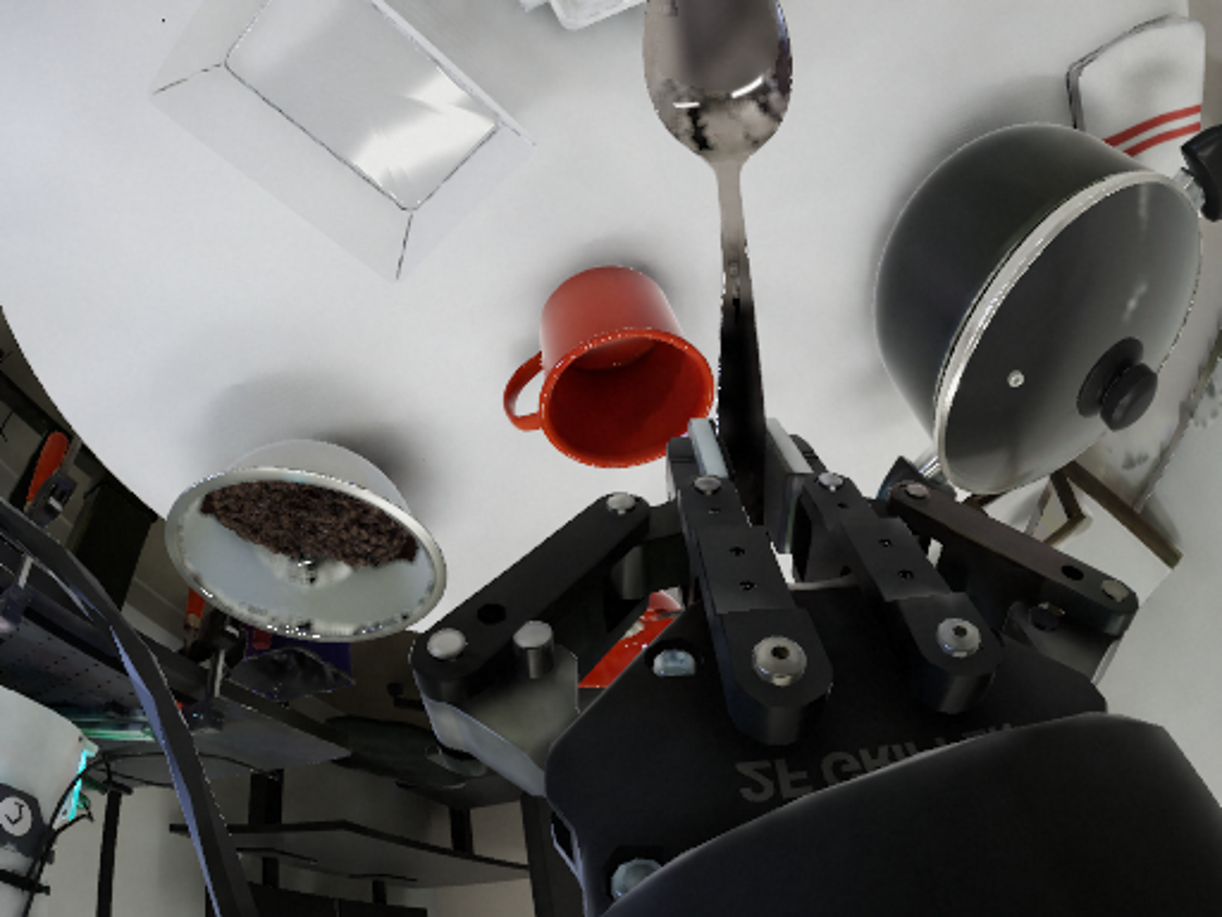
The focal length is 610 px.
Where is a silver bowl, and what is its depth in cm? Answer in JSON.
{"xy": [387, 605], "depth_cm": 44.0}
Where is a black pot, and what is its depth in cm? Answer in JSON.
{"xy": [963, 201], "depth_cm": 27.2}
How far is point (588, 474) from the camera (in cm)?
46.2
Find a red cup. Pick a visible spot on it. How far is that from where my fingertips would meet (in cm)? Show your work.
Where the fingertips would meet: pixel (728, 449), depth ≈ 17.0 cm
Red cup: pixel (595, 321), depth ≈ 29.5 cm
Forward = object depth - fingertip depth = 29.5 - 17.0 = 12.5 cm
Right of the fingertips ≈ -4.1 cm
Down from the fingertips ≈ -6.5 cm
Straight-line distance = √(forward² + right² + down²) = √(12.5² + (-4.1)² + (-6.5)²) = 14.7 cm
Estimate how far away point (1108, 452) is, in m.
1.235
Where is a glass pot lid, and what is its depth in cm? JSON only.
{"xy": [1122, 282], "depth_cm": 23.2}
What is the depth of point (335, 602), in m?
0.446
